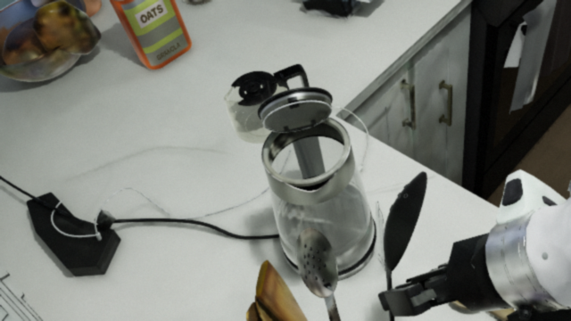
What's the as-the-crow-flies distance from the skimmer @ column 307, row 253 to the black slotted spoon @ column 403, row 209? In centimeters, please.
Around 12.0 cm.

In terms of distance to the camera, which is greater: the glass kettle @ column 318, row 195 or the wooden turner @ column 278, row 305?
Probably the glass kettle.

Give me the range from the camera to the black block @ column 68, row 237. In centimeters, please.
I'd estimate 102.9 cm.

